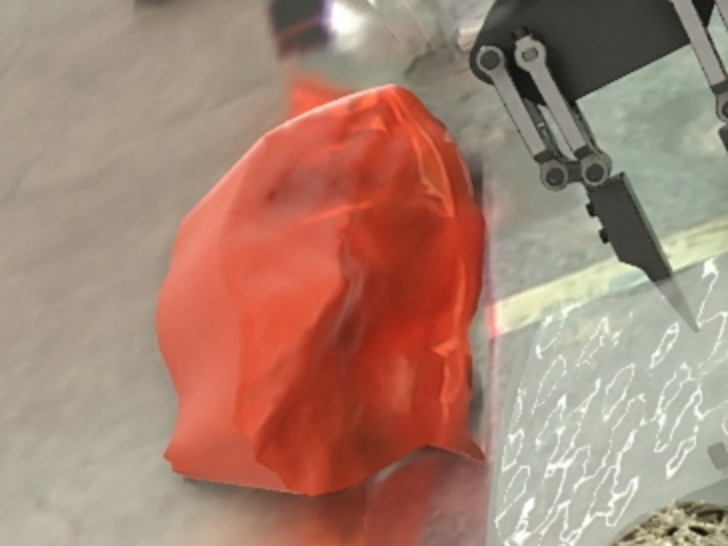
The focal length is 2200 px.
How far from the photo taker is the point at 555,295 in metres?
0.859

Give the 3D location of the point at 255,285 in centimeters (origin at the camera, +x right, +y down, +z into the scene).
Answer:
(-4.1, 0.4, 82.5)

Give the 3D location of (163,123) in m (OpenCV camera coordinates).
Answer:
(-0.101, -0.075, 1.103)

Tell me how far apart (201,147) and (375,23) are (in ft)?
0.341

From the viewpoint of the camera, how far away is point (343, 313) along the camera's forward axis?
2.627 feet

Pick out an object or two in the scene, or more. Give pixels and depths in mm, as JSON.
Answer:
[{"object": "clear bag", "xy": [577, 403], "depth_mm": 653}, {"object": "red plastic bag", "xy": [321, 267], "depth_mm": 805}]

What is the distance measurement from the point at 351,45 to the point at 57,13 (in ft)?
0.827

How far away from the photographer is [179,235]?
1006 millimetres

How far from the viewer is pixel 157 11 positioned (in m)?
1.193

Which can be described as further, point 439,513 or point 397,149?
point 397,149

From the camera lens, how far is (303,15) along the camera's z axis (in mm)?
1112

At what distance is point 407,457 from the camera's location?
83.3cm

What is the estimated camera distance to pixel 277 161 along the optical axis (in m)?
0.919

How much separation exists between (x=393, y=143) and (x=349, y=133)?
20 millimetres

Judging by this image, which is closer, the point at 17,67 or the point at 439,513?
the point at 439,513

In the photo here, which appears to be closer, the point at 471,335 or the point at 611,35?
the point at 611,35

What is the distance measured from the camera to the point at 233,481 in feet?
2.716

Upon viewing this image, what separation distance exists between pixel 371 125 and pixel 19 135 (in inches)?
11.97
